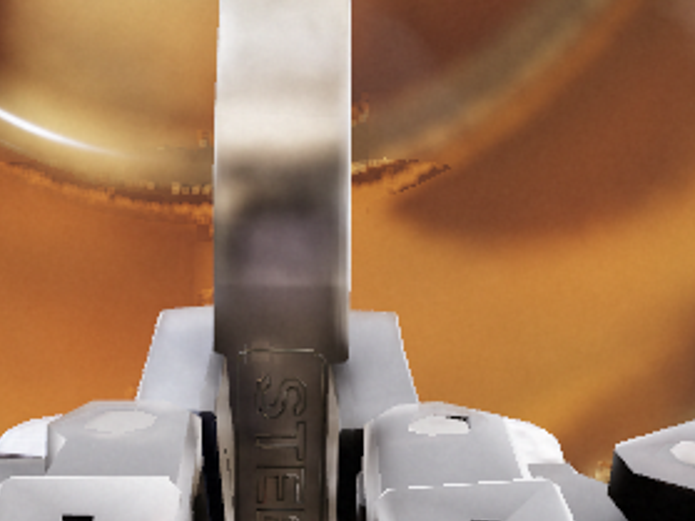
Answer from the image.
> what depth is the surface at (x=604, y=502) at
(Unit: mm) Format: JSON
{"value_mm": 135}
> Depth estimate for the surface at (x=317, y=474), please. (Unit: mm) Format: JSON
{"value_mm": 166}
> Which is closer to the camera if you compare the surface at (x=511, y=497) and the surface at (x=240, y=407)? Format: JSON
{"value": "surface at (x=511, y=497)"}
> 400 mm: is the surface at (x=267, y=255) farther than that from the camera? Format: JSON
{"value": false}
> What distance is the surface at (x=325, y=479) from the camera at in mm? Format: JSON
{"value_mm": 166}
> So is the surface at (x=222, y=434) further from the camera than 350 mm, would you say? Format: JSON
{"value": false}
